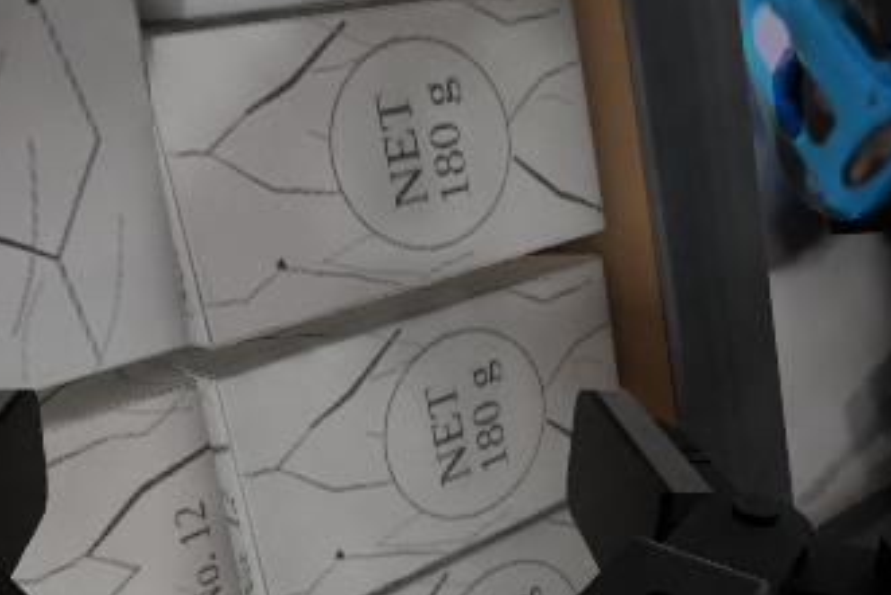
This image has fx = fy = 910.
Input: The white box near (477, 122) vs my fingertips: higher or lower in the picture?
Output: Higher
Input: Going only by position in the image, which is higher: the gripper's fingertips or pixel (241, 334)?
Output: Pixel (241, 334)
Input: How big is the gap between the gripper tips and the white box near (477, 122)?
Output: Approximately 6 inches
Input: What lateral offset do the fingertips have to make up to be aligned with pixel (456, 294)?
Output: Right: 2 inches
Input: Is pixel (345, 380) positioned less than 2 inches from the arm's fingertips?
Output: No
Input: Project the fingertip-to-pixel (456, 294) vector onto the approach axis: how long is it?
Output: Approximately 5 inches
